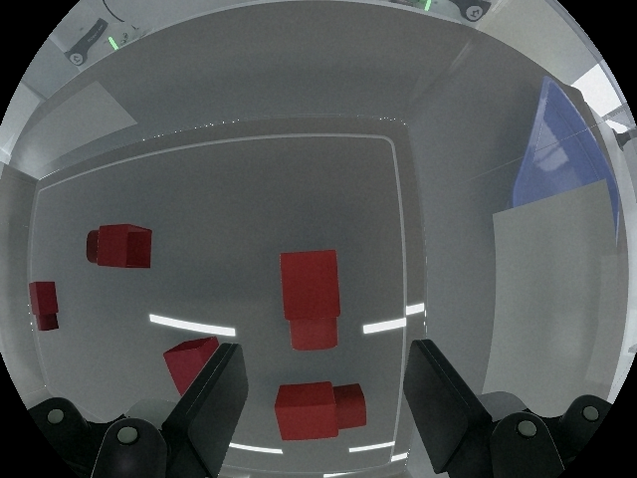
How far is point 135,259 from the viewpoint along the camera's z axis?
153 mm

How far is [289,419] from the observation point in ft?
0.377

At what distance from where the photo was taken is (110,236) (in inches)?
4.91

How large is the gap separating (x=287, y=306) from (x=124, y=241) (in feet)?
0.410

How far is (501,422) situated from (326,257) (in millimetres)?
111

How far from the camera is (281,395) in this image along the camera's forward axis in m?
0.130

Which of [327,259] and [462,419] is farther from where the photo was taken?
[327,259]

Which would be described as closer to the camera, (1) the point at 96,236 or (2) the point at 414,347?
(2) the point at 414,347

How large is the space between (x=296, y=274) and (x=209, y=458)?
0.100m

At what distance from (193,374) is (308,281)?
0.323ft

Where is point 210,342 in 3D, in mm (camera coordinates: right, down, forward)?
(-74, 71, 138)

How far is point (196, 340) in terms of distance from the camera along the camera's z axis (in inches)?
5.82

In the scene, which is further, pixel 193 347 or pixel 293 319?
pixel 193 347

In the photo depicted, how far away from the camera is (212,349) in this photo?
13.6cm

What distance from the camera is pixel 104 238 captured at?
0.124 meters

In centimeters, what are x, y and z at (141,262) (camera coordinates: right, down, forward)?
(-14.6, 1.9, 15.3)

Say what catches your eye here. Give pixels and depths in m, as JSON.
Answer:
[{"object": "red block", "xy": [318, 291], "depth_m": 0.125}]

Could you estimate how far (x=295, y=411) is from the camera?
0.116 meters
